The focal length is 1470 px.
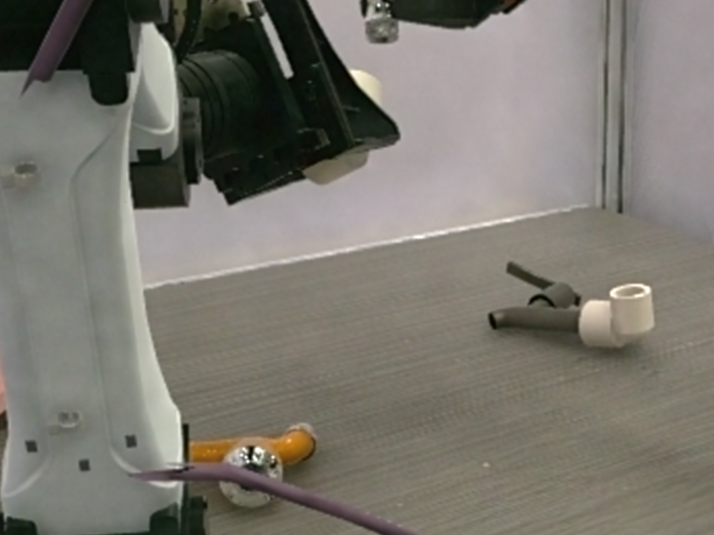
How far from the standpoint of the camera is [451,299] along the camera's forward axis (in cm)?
133.5

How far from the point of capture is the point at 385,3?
91.3 centimetres

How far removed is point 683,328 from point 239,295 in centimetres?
41.0

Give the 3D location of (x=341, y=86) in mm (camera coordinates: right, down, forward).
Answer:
(-9, -105, 859)

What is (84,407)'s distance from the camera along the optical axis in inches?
20.47

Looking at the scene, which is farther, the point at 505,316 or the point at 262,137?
the point at 505,316

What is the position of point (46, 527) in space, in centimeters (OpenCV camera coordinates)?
(-11.3, 9.6, 55.3)

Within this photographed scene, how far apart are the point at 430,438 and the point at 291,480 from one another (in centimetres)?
11.2

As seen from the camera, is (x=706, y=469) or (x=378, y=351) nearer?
(x=706, y=469)

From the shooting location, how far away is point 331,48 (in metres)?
0.839

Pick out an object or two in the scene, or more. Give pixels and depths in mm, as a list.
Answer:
- white pipe elbow (602, 330): 1171 mm
- dark water faucet (548, 310): 1218 mm

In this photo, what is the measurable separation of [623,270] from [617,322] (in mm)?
251

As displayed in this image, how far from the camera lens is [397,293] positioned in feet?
4.459

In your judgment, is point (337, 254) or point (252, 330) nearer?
point (252, 330)

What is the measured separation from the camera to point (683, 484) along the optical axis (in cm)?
93.7

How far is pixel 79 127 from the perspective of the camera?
1.494 ft

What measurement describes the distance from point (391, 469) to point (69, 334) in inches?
19.92

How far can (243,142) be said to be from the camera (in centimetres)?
81.0
